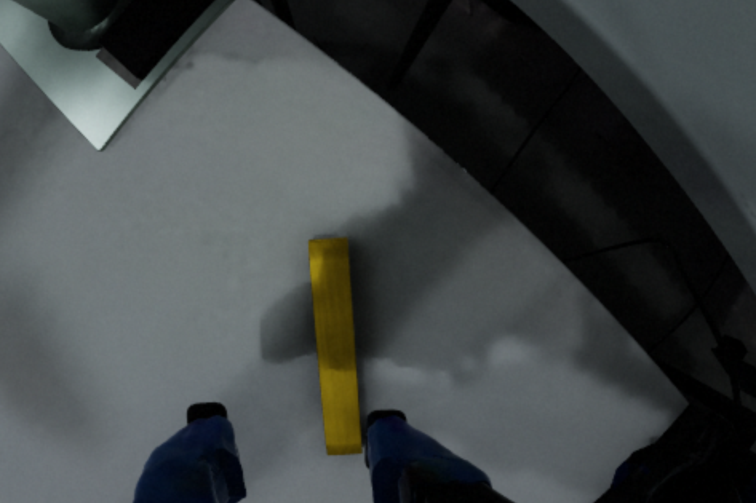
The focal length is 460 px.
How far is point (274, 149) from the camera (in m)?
0.15
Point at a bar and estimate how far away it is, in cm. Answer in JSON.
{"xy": [331, 315], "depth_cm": 15.0}
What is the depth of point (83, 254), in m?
0.16
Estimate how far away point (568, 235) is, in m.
0.89
